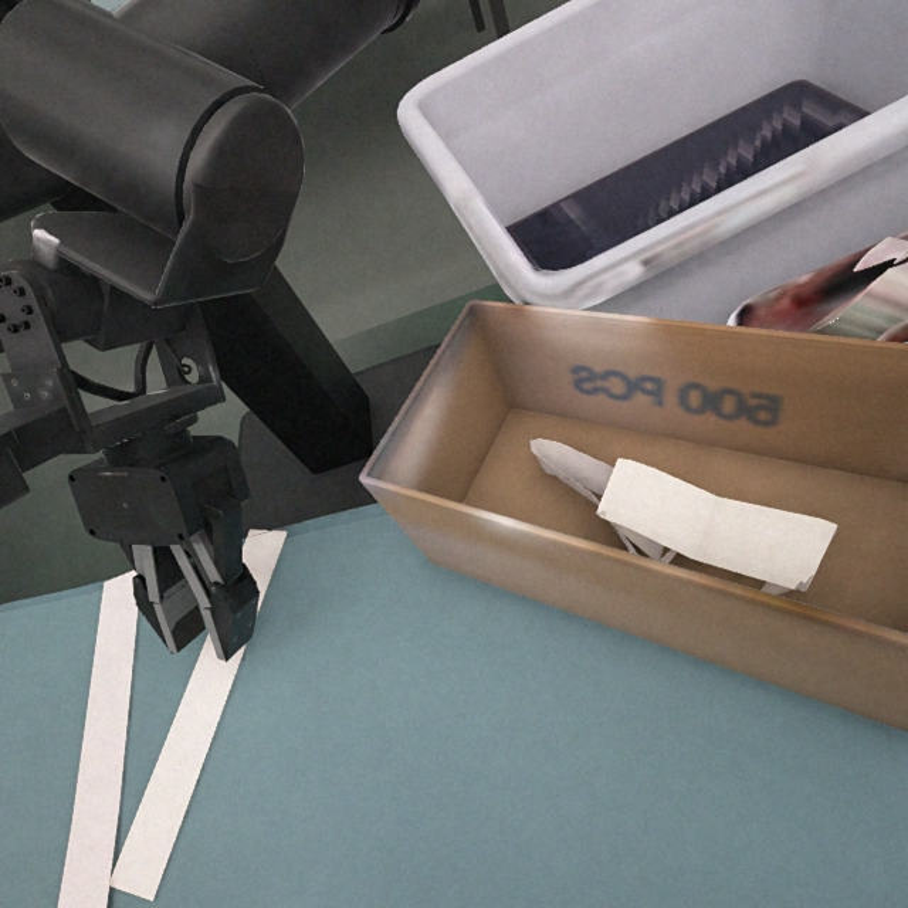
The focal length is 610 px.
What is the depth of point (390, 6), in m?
0.36
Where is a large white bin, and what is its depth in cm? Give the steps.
Position in the image: (803, 294)
Endpoints: (808, 271), (827, 314)
Apparent size = sqrt((827 - 808)^2 + (314 - 271)^2) = 47 px
True size: about 5.3 cm
Distance = focal length * true size / apparent size = 610 * 5.3 / 47 = 68.8 cm
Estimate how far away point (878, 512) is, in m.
0.33
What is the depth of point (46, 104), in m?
0.26
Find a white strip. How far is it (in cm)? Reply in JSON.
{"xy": [92, 847], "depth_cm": 37.4}
